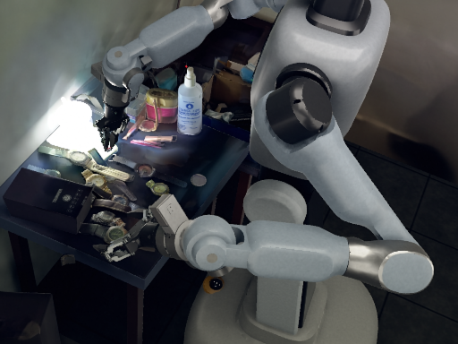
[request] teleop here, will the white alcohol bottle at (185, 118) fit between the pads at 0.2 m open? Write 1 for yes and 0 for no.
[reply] 1
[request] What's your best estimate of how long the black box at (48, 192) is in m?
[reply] 0.21
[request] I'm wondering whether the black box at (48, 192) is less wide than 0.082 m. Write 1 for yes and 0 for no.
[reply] 0
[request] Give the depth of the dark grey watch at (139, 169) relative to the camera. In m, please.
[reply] 1.84
